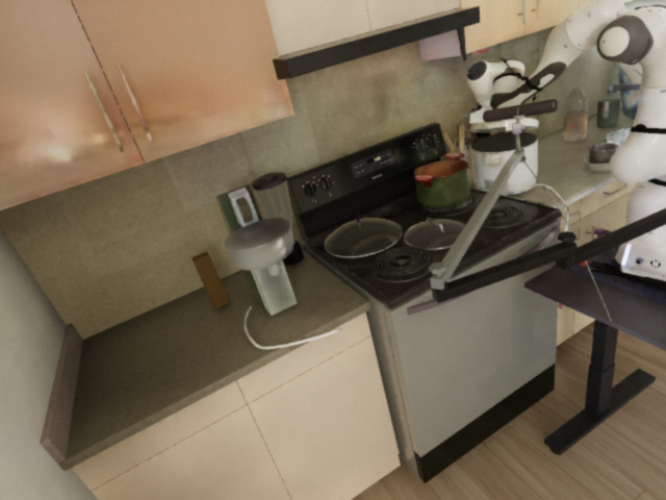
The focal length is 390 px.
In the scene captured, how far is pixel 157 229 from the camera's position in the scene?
1471 millimetres

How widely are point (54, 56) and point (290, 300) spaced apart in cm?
93.2

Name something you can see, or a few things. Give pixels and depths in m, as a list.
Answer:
- grey appliance (248, 236): 1.202 m
- dark round lid (265, 179): 1.449 m
- brown rectangular block (213, 286): 1.436 m
- glass pot lid (445, 233): 1.425 m

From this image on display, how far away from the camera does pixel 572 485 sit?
151.4 cm

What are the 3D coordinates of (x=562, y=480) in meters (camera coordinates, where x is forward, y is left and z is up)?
(1.538, -0.880, -0.887)

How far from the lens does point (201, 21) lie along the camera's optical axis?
3.525ft

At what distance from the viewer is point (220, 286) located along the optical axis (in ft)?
4.738

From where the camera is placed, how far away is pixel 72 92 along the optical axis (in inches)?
39.01

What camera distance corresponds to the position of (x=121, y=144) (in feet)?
3.442

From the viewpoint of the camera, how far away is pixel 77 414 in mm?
1111

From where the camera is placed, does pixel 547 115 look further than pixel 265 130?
Yes

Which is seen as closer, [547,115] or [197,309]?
[197,309]

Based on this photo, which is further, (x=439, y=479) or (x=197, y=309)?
(x=439, y=479)

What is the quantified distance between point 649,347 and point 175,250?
2.277 m

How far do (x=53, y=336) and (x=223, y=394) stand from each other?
62.3 centimetres

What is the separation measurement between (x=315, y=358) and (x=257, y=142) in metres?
0.859

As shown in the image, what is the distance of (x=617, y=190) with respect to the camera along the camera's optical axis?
1727 millimetres

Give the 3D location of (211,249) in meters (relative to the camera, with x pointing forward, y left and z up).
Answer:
(1.593, 0.498, 0.002)
